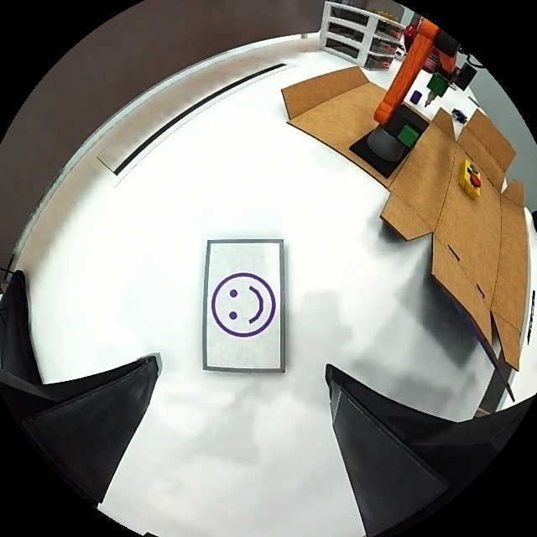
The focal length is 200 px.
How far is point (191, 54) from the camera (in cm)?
20.9
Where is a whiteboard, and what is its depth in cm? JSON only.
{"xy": [251, 279], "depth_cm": 14.8}
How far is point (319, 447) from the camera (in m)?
0.122
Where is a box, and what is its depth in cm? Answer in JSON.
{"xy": [426, 179], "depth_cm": 18.4}
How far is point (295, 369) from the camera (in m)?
0.140
